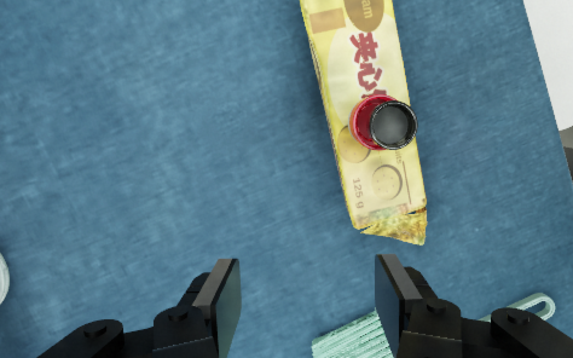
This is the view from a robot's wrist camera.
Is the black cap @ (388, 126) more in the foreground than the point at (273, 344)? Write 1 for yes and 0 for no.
1
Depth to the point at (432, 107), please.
29.9 cm
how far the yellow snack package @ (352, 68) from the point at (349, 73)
0.3 cm
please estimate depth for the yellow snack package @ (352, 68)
25.2 cm
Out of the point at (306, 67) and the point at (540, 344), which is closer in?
the point at (540, 344)
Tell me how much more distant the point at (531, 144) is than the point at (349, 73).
4.8 cm
